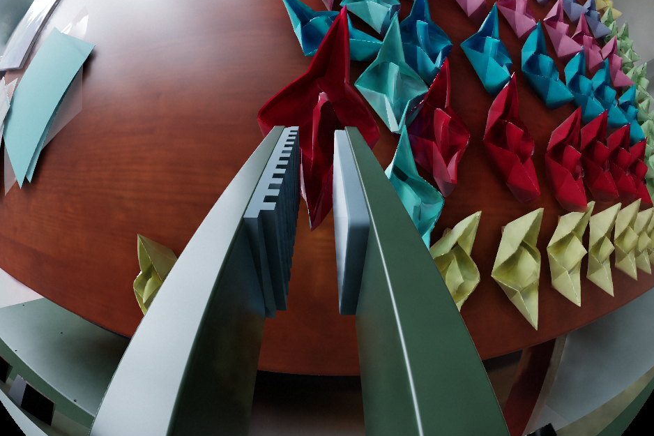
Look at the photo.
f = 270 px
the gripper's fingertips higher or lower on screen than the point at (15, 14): lower
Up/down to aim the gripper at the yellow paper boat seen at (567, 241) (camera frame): down
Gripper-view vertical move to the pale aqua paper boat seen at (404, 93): up
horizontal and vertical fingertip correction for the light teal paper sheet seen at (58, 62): 27.6cm to the left; 7.6cm up
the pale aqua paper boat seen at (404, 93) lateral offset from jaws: 5.0cm to the right
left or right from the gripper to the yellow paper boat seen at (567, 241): right
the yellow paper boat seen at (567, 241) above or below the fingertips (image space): below
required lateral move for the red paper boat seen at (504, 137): right
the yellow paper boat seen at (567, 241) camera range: 13.5cm
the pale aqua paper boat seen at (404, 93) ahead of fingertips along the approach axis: 7.8cm
